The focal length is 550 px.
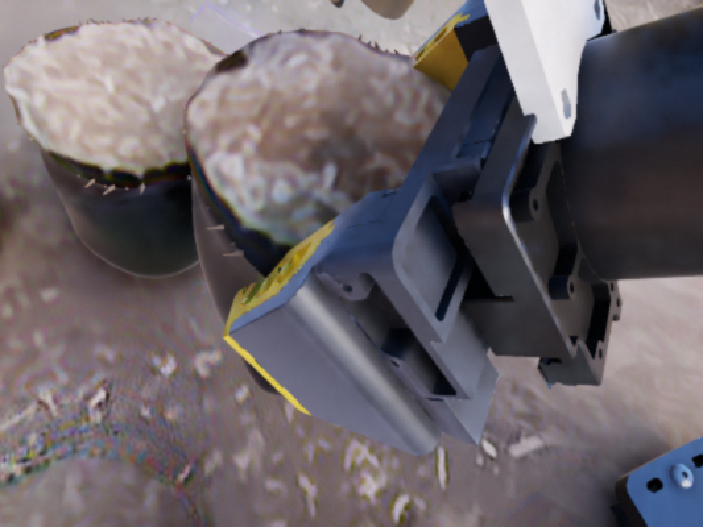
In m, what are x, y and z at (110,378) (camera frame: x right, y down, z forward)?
(-0.123, 0.059, 0.285)

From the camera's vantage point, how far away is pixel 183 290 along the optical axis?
32.0 cm

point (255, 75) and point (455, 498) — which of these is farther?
point (455, 498)

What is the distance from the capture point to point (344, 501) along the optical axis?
0.272 meters

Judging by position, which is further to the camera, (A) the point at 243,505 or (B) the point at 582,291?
(A) the point at 243,505

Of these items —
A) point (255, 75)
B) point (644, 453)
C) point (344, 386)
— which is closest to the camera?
point (344, 386)

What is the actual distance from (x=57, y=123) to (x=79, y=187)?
0.027 metres

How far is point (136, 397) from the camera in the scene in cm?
28.3

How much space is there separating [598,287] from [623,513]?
209 mm

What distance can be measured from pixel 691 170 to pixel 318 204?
0.086 meters

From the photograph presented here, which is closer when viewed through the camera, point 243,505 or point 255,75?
point 255,75

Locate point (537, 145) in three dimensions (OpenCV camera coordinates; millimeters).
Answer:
(37, -23, 106)

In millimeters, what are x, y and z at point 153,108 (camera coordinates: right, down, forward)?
(-85, -67, 240)

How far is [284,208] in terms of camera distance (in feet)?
0.474

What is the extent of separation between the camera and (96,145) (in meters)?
0.229

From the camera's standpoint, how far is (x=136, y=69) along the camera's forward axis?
0.821 ft

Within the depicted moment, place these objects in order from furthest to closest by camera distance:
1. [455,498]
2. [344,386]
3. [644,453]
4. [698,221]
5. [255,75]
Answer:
[644,453] → [455,498] → [255,75] → [344,386] → [698,221]

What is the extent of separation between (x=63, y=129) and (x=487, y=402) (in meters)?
0.201

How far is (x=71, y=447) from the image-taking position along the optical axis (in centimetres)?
26.4

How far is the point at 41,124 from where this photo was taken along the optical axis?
23.2 cm

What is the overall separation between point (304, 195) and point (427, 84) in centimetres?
6.3

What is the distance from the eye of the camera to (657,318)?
354 millimetres

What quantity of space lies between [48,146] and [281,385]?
15.8 centimetres
